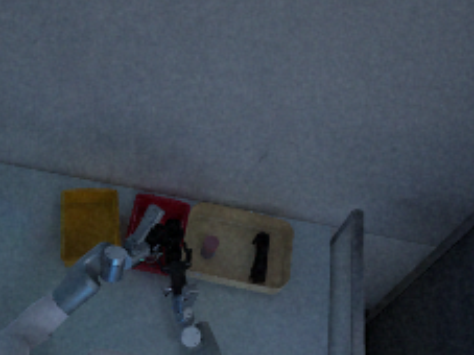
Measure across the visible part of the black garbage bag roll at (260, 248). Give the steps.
True size ~ 17.1 cm
Edge pixels: (257, 281), (262, 231)
Apparent size = sqrt((262 - 257)**2 + (281 - 231)**2) = 50 px
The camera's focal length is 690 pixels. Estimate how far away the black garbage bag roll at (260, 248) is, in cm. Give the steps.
Depth = focal length * true size / apparent size = 690 * 17.1 / 50 = 236.0 cm
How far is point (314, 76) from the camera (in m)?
1.772
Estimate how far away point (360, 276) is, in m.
2.055
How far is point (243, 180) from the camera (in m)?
2.229
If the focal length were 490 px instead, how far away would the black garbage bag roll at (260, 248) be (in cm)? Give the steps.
Depth = focal length * true size / apparent size = 490 * 17.1 / 50 = 167.6 cm
